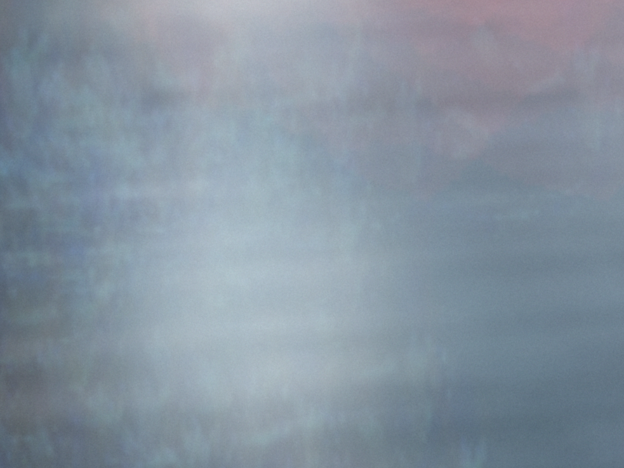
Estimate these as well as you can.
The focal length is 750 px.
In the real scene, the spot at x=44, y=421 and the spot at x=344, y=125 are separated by 81 mm, point to point.
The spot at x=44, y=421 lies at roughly 138 mm from the camera.
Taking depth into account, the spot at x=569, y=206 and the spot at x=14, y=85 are 116 mm apart.
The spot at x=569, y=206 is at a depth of 148 mm.
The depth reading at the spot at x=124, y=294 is 145 mm.
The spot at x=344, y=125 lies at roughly 153 mm from the camera.
